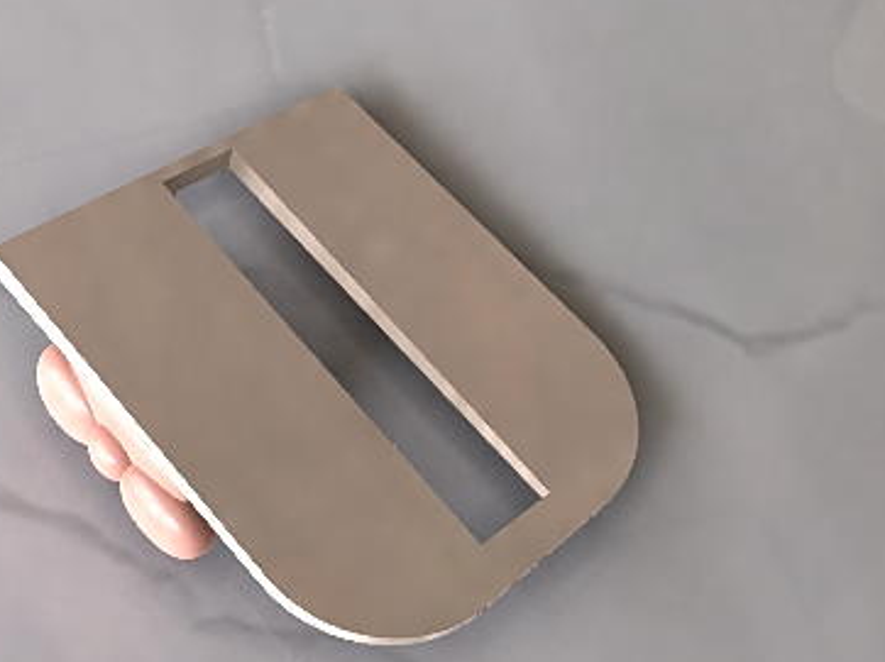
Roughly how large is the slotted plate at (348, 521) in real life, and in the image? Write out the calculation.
Physical size ≈ 13.8 cm
Edge pixels: (147, 174), (504, 590)
Size in pixels = √((504 - 147)² + (590 - 174)²) = 548 px
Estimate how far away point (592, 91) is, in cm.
39.5
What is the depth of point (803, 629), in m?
0.321
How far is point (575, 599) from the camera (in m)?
0.325
